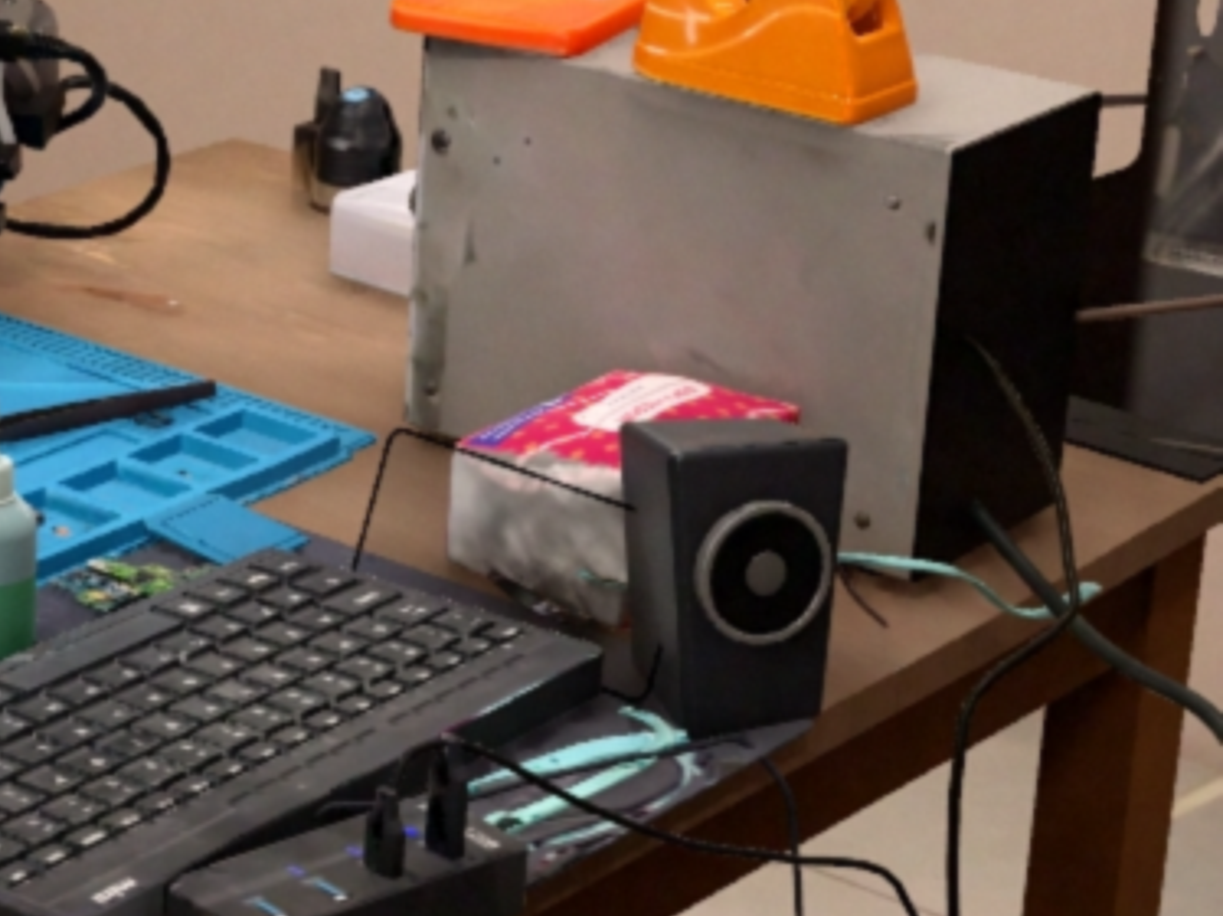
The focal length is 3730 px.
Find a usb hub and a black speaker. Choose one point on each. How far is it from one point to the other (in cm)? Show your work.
Usb hub: at (371, 881), depth ≈ 107.1 cm
Black speaker: at (704, 547), depth ≈ 120.8 cm
Offset in the image plane ≈ 14.3 cm
Depth offset = 120.8 - 107.1 = 13.7 cm
Distance = √(offset in the image plane² + depth offset²) = √(14.3² + 13.7²) = 19.8 cm
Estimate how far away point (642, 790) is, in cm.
118.4
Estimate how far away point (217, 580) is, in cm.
130.2
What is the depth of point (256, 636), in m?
1.249
